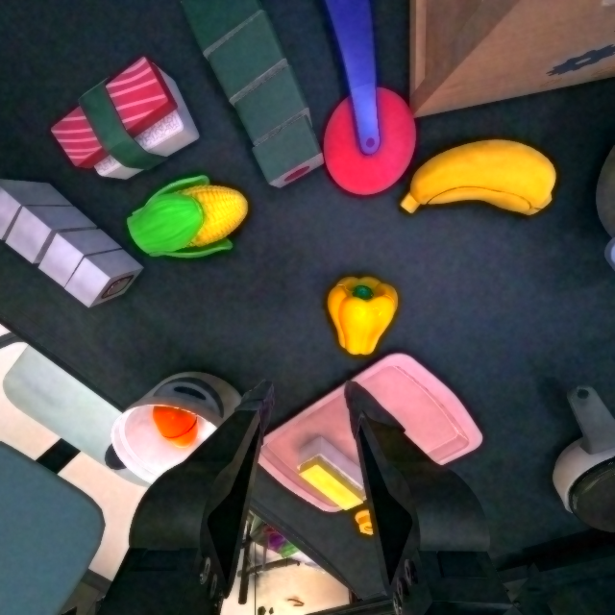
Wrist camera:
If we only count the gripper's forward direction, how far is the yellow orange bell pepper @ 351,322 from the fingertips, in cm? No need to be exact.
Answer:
4 centimetres
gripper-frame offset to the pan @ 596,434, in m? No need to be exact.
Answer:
right: 0.24 metres, down: 0.08 metres, forward: 0.03 metres
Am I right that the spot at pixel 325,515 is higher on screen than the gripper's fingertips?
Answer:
no
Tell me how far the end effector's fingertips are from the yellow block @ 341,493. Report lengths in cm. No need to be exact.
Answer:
19 centimetres
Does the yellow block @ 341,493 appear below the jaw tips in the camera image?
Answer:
yes
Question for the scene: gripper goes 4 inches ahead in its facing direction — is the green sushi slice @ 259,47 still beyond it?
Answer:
no
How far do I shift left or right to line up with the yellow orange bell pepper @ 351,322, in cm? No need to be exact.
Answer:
right: 3 centimetres
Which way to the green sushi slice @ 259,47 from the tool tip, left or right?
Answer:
left
